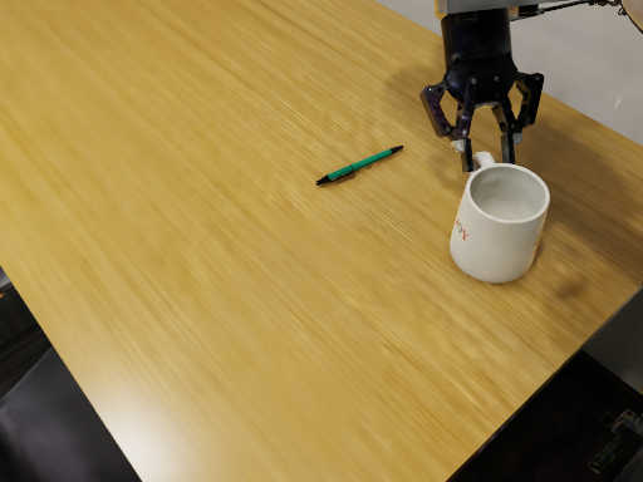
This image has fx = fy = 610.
Tell me how far into the scene pixel (513, 25) sits, measured from the camera. Answer in a sentence.

The range from the camera to pixel (513, 25) is 107.9 cm.

Estimate depth: the green pen located at (340, 172). Answer in a sentence.

In this image, the depth of the green pen located at (340, 172) is roughly 81.4 cm.

Please report the distance between the lens and pixel (58, 232). Answer in a sentence.

The distance between the lens and pixel (58, 232) is 78.2 cm.

